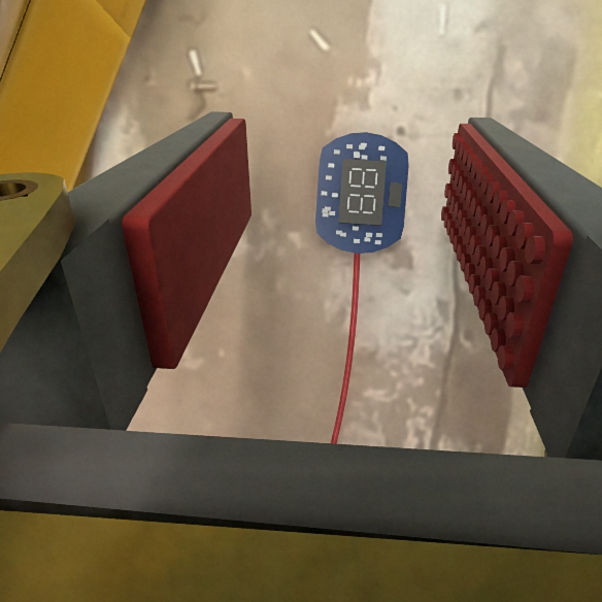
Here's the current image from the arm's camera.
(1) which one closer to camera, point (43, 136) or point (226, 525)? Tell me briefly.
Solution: Looks like point (226, 525).
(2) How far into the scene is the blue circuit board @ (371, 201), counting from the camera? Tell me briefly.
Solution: Close to 124mm.
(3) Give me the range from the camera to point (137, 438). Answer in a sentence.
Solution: I'd estimate 26mm.
